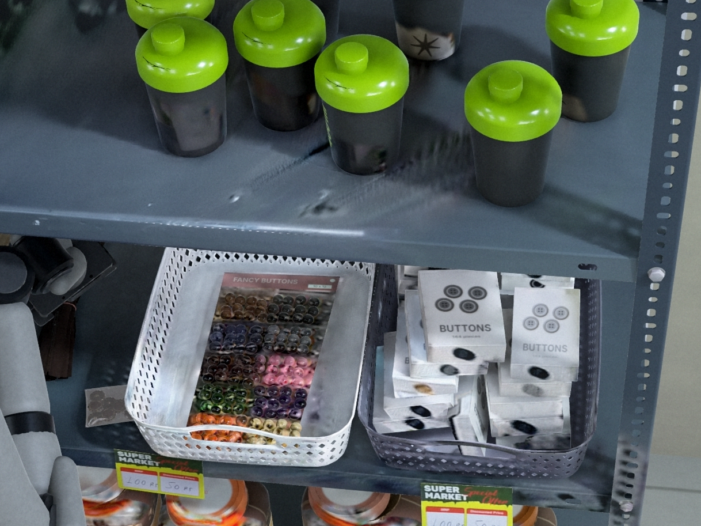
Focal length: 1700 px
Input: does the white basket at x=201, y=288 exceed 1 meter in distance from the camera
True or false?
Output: True
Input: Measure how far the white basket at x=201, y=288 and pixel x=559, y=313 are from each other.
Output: About 0.47 meters
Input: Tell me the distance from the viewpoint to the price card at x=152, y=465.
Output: About 1.94 meters
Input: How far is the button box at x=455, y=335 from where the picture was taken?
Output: About 1.82 meters
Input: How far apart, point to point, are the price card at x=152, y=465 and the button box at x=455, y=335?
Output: About 0.39 meters
